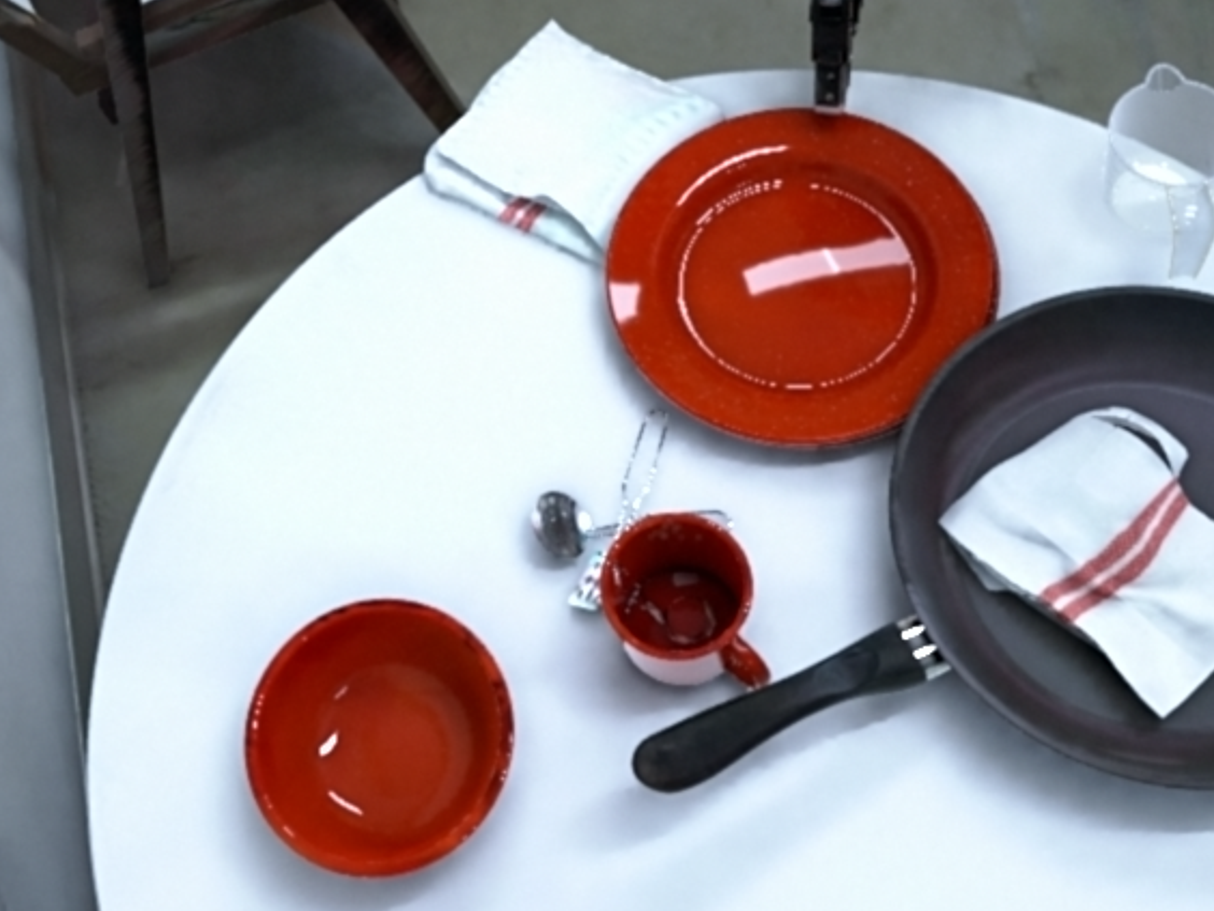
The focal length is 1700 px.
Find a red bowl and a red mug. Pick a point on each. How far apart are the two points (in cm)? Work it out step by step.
Red bowl: at (373, 782), depth ≈ 106.7 cm
Red mug: at (672, 545), depth ≈ 107.3 cm
Difference in the image plane ≈ 24.0 cm
Depth difference = 107.3 - 106.7 = 0.6 cm
Straight-line distance = sqrt(difference in the image plane^2 + depth difference^2) = sqrt(24.0^2 + 0.6^2) = 24.0 cm
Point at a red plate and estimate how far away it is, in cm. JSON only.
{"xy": [717, 278], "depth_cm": 118.7}
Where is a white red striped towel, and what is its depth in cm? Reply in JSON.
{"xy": [1146, 610], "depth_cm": 101.4}
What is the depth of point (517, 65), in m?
1.291
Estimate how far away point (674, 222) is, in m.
1.204
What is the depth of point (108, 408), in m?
2.083
